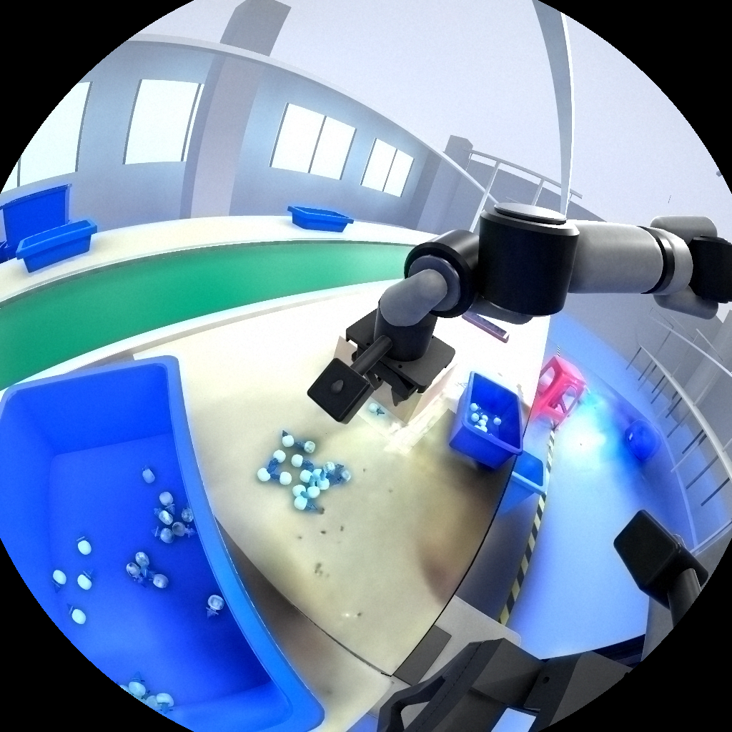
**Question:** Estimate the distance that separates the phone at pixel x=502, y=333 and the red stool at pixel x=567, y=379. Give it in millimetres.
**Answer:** 1309mm

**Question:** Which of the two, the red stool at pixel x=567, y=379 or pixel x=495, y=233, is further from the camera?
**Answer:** the red stool at pixel x=567, y=379

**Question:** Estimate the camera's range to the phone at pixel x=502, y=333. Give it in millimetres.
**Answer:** 781mm

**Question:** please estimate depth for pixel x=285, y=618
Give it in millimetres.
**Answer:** 155mm

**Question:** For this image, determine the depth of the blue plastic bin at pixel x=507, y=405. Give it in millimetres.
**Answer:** 439mm

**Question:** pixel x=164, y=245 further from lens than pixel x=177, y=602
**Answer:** yes

